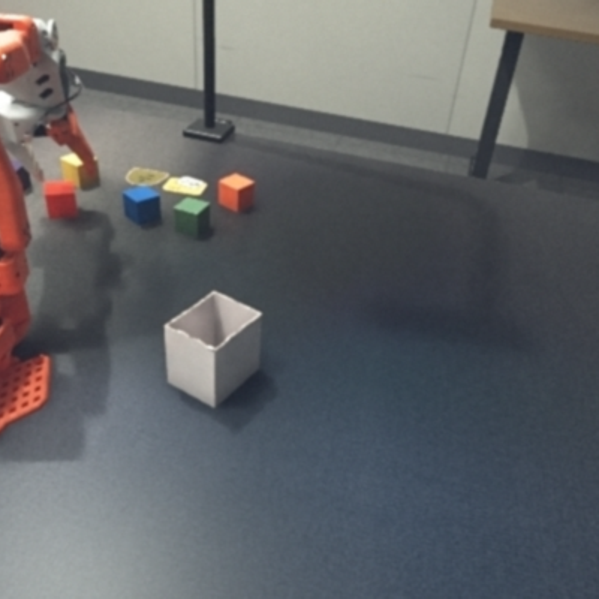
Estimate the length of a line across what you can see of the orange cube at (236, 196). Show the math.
Real size ≈ 4.7 cm
Opposite edges: (236, 173), (236, 211)
Size in the image = 211 − 173 = 38 px
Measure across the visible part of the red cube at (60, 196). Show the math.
Real size ≈ 4.1 cm
Opposite edges: (58, 181), (63, 218)
Size in the image = √((63 − 58)² + (218 − 181)²) = 37 px
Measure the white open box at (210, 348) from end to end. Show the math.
Real size ≈ 8.1 cm
Opposite edges: (188, 393), (234, 301)
Size in the image = √((234 − 188)² + (393 − 301)²) = 103 px
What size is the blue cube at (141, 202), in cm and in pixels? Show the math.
Real size ≈ 4.3 cm
Opposite edges: (140, 187), (144, 224)
Size in the image = √((144 − 140)² + (224 − 187)²) = 37 px
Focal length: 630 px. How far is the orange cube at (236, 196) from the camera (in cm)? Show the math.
Depth = focal length × real size ÷ size in the image = 630 × 4.7 ÷ 38 = 77.9 cm
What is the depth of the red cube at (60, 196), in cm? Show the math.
Depth = focal length × real size ÷ size in the image = 630 × 4.1 ÷ 37 = 69.8 cm
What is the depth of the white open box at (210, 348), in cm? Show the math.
Depth = focal length × real size ÷ size in the image = 630 × 8.1 ÷ 103 = 49.5 cm
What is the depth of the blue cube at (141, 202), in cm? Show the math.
Depth = focal length × real size ÷ size in the image = 630 × 4.3 ÷ 37 = 73.2 cm
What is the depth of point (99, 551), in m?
0.386
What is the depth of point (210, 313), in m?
0.522
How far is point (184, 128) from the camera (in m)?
0.939
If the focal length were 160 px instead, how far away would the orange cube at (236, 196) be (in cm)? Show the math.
Depth = focal length × real size ÷ size in the image = 160 × 4.7 ÷ 38 = 19.8 cm
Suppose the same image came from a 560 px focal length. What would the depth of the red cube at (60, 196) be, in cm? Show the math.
Depth = focal length × real size ÷ size in the image = 560 × 4.1 ÷ 37 = 62.1 cm
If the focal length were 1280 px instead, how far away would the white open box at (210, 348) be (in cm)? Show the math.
Depth = focal length × real size ÷ size in the image = 1280 × 8.1 ÷ 103 = 100.7 cm
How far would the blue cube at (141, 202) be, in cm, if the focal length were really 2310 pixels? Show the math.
Depth = focal length × real size ÷ size in the image = 2310 × 4.3 ÷ 37 = 268.5 cm
